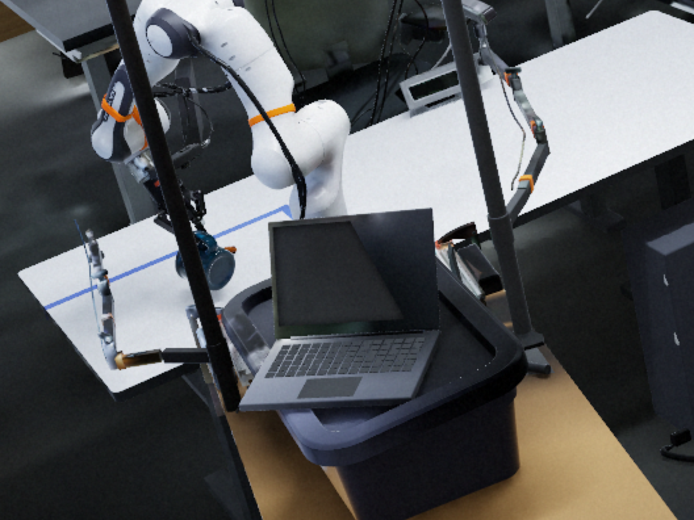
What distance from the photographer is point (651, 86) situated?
4.487m

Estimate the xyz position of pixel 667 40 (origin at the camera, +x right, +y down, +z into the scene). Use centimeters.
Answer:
(83.9, -57.7, 472.3)

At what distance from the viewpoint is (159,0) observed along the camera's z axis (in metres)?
3.589

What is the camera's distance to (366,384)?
297.8 cm

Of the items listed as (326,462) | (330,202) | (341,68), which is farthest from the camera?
(341,68)

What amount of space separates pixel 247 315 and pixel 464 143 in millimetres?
1243

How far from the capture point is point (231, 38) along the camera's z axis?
345.7cm

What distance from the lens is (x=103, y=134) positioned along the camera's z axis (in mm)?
3789

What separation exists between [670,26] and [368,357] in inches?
82.05

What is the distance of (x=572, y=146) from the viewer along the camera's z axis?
428.6 cm

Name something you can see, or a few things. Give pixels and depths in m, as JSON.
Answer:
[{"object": "laptop", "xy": [364, 268], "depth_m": 3.126}]

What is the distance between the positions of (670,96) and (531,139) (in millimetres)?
362

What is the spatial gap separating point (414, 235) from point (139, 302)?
1.169 metres

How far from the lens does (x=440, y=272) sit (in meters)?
3.241

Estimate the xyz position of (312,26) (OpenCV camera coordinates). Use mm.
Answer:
(-106, -707, 5461)

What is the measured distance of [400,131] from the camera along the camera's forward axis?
4.603 meters

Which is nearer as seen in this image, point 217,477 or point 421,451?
point 421,451

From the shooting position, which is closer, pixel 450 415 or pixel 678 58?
pixel 450 415
